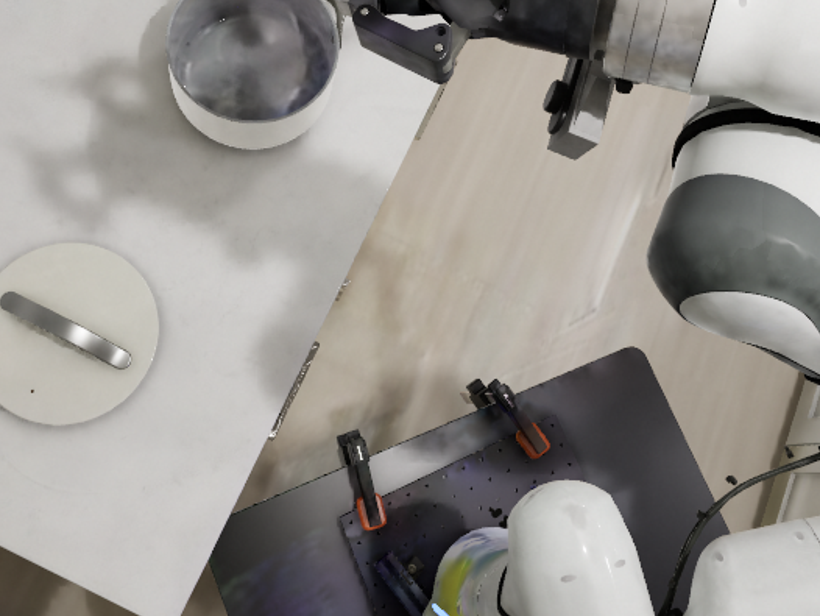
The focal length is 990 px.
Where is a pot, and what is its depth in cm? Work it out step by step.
Position in the image: (234, 17)
Endpoints: (165, 36), (335, 76)
Size in the image = sqrt((335 - 165)^2 + (76 - 36)^2) = 175 px
Physical size ≈ 20.4 cm
Distance from the camera = focal length * physical size / size in the image = 990 * 20.4 / 175 = 115.4 cm
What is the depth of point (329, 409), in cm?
205.6
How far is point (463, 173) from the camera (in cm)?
224.9
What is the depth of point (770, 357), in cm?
221.4
